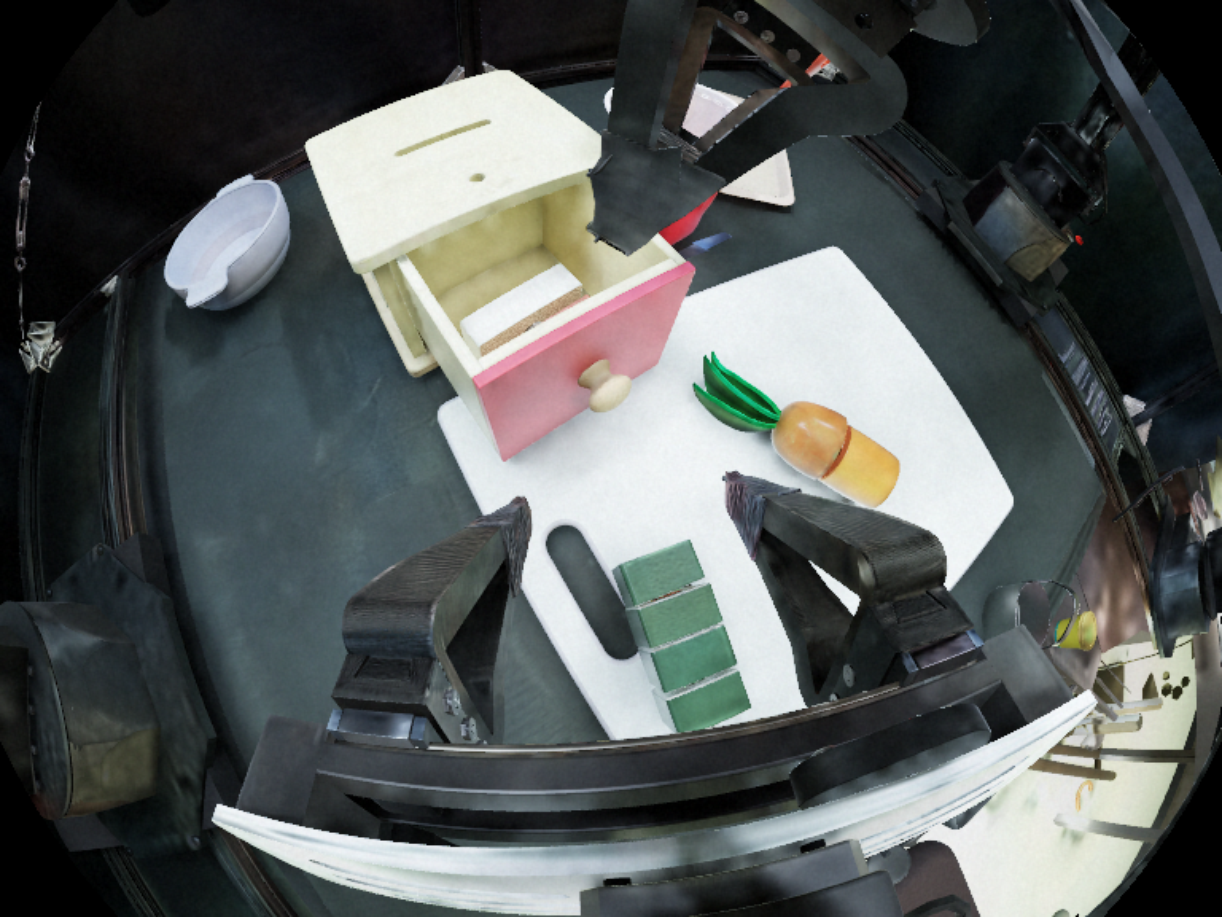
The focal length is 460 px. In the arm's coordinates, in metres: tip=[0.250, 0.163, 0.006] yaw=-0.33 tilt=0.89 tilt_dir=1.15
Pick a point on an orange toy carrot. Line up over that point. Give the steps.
Orange toy carrot: pixel (799, 444)
Spot straight below the gripper: (600, 542)
Gap right in the picture ≈ 0.110 m
Gap up in the picture ≈ 0.039 m
Picture right, in the arm's axes = (cos(yaw), sin(yaw)) = (cos(-0.33), sin(-0.33)) = (0.946, -0.324)
Picture up, in the arm's axes = (-sin(yaw), cos(yaw)) = (0.324, 0.946)
Move = gap right × picture right + gap up × picture up = 0.110 × (0.946, -0.324) + 0.039 × (0.324, 0.946) = (0.117, 0.001) m
Target = tip + move = (0.250, 0.163) + (0.117, 0.001) = (0.367, 0.164) m
Distance to move = √(0.117² + 0.001²) = 0.117 m
Lined up before moving (within 0.02 m)? 0.117 ≥ 0.02, so no
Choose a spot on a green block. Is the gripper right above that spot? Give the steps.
Green block: pixel (686, 618)
Spot straight below the gripper: (600, 542)
Gap right in the picture ≈ 0.032 m
Gap up in the picture ≈ -0.044 m
Picture right, in the arm's axes = (cos(yaw), sin(yaw)) = (cos(-0.33), sin(-0.33)) = (0.946, -0.324)
Picture up, in the arm's axes = (-sin(yaw), cos(yaw)) = (0.324, 0.946)
Move = gap right × picture right + gap up × picture up = 0.032 × (0.946, -0.324) + (-0.044) × (0.324, 0.946) = (0.016, -0.052) m
Target = tip + move = (0.250, 0.163) + (0.016, -0.052) = (0.266, 0.111) m
Distance to move = √(0.016² + (-0.052)²) = 0.054 m
Lined up (within 0.02 m)? 0.054 ≥ 0.02, so no
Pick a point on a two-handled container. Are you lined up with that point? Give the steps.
Two-handled container: pixel (234, 273)
Spot straight below the gripper: (600, 542)
Gap right in the picture ≈ -0.258 m
Gap up in the picture ≈ 0.191 m
Picture right, in the arm's axes = (cos(yaw), sin(yaw)) = (cos(-0.33), sin(-0.33)) = (0.946, -0.324)
Picture up, in the arm's axes = (-sin(yaw), cos(yaw)) = (0.324, 0.946)
Move = gap right × picture right + gap up × picture up = -0.258 × (0.946, -0.324) + 0.191 × (0.324, 0.946) = (-0.182, 0.264) m
Target = tip + move = (0.250, 0.163) + (-0.182, 0.264) = (0.068, 0.427) m
Distance to move = √((-0.182)² + 0.264²) = 0.321 m
Lined up (within 0.02 m)? 0.321 ≥ 0.02, so no
